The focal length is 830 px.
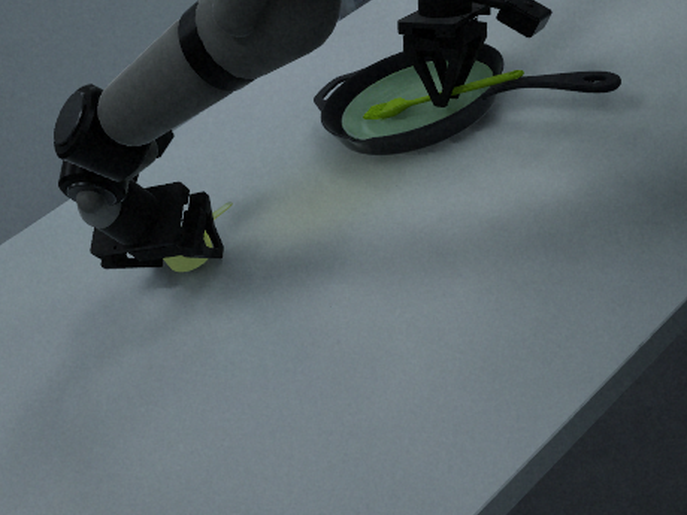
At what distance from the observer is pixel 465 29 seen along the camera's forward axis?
86.8cm

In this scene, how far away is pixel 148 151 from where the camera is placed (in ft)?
2.206

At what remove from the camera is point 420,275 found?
739 mm

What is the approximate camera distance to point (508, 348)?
63.4 cm

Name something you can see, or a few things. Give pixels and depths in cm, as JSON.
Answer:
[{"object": "black cast iron frying pan", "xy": [381, 145], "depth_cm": 90.6}, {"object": "green silicone basting brush", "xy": [396, 106], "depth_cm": 96.8}]

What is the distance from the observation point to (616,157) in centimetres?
78.2

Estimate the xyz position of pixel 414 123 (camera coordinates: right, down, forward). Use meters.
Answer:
(0.080, -0.153, 0.951)

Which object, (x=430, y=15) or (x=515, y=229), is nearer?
(x=515, y=229)

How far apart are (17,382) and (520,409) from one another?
504 mm

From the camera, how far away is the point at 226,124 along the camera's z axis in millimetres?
1156

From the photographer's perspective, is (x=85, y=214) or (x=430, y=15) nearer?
(x=85, y=214)

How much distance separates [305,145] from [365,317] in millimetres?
361

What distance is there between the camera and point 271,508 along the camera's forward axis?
1.924 feet

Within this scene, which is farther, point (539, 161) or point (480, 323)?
point (539, 161)

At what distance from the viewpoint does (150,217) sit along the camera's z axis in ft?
2.563

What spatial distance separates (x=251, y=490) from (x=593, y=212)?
0.369 m

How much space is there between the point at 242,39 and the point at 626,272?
349 mm

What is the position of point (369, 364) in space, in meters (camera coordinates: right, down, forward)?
(0.020, 0.085, 0.670)
